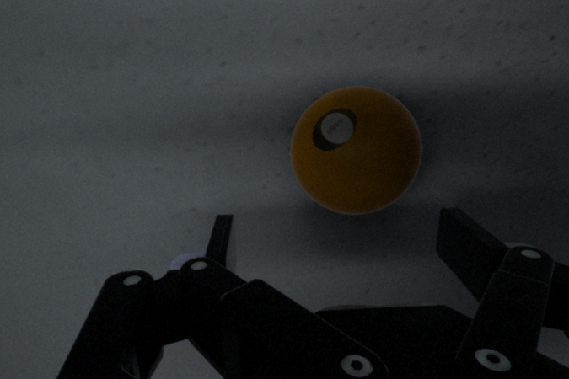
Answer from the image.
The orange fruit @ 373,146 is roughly 2.3 inches across.
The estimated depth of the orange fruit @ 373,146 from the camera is 6.1 inches.
